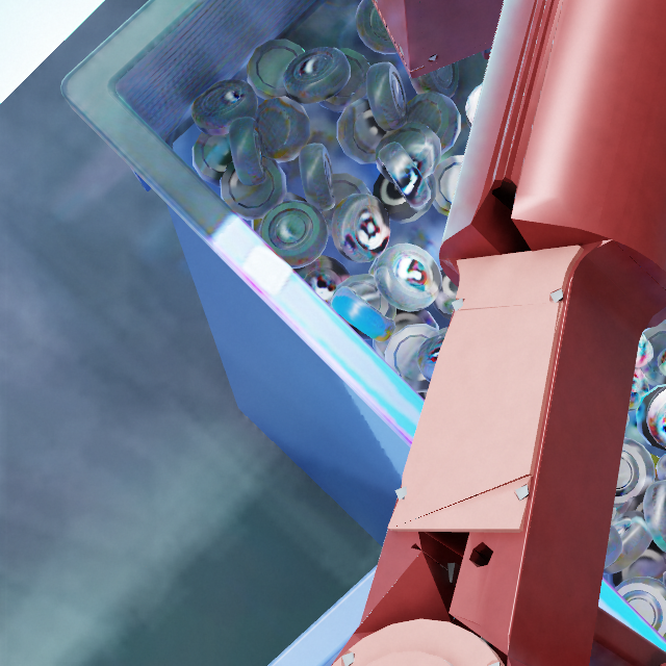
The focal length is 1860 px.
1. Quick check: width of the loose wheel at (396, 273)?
34 mm
